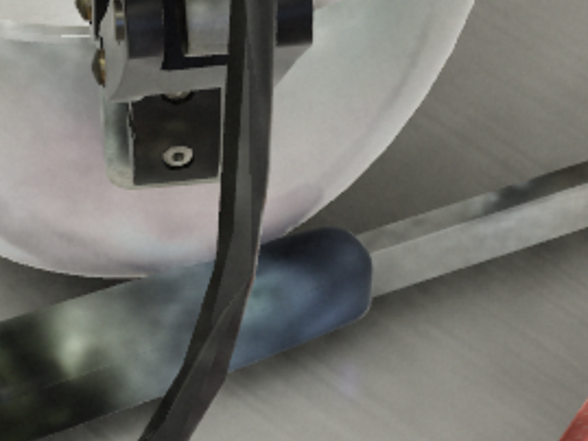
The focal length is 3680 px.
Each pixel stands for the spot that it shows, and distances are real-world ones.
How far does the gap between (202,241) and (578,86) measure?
0.354 ft

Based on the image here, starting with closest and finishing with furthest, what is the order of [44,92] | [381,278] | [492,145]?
[44,92]
[381,278]
[492,145]

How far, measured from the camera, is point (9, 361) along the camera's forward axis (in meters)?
0.60

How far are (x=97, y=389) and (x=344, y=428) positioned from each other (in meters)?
0.04

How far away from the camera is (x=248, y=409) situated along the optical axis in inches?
24.12

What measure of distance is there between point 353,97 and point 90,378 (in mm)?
64

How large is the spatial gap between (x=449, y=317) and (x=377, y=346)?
15mm

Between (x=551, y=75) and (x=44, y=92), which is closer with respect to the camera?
(x=44, y=92)

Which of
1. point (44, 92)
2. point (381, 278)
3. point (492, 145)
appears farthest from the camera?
point (492, 145)

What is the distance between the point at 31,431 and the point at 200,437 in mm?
28

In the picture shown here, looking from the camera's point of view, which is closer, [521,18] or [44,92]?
[44,92]

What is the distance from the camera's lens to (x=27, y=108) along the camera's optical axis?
570 mm

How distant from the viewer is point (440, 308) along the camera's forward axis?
633 mm

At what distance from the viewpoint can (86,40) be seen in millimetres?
559

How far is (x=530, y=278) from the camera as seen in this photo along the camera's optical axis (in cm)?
64.0

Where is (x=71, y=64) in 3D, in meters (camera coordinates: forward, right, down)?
(0.562, -0.034, -0.024)

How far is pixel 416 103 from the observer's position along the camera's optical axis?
61.2 centimetres

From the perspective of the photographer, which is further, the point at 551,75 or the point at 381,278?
the point at 551,75

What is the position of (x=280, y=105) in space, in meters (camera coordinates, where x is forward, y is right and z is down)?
(0.576, -0.002, -0.018)

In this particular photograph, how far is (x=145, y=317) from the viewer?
0.61 metres

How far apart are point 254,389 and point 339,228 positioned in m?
0.03

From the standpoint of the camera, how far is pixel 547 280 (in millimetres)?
639

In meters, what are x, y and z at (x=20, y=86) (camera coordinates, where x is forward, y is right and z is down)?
(0.566, -0.042, -0.021)
